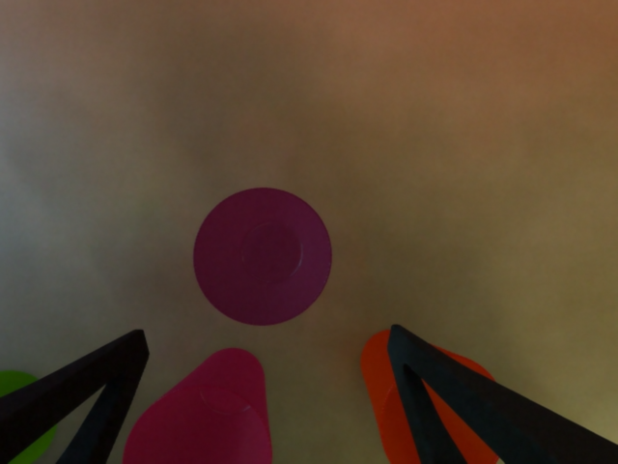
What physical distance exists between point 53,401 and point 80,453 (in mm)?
27

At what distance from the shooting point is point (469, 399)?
63 millimetres

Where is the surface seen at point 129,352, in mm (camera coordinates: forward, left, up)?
(90, 63, -42)

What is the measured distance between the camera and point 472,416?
63mm

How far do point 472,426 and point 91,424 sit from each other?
0.109 m

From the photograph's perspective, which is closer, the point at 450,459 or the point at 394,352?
the point at 450,459

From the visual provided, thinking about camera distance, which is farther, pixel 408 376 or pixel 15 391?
pixel 408 376

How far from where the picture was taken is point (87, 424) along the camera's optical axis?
0.259 ft

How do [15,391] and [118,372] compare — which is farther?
[118,372]

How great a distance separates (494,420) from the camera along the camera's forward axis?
0.056 metres

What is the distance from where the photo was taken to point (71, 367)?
0.231ft

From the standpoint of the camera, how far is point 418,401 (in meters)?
0.090

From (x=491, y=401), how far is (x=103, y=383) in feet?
0.350

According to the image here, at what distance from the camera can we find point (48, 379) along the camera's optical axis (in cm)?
6.5

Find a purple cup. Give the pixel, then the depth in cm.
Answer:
[270, 256], 22.7 cm

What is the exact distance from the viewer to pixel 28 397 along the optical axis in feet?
0.191

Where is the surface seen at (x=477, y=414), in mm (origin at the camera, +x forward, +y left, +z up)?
(61, -40, -43)

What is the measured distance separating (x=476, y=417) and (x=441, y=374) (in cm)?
1.3
